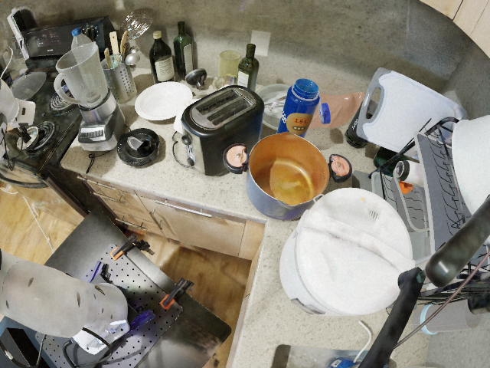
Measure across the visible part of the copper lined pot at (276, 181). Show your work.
Real span ≈ 24.1 cm
Edges: (247, 194), (312, 144)
Span in the image = sqrt((312 - 247)^2 + (194 - 144)^2) = 82 px
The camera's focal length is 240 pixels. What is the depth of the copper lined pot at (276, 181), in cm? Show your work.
Distance = focal length * real span / span in the image = 240 * 24.1 / 82 = 70.5 cm
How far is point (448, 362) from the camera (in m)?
0.388
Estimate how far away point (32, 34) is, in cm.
73.2
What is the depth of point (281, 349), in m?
0.617
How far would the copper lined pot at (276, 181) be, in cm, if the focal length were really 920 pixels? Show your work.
Distance = focal length * real span / span in the image = 920 * 24.1 / 82 = 270.4 cm
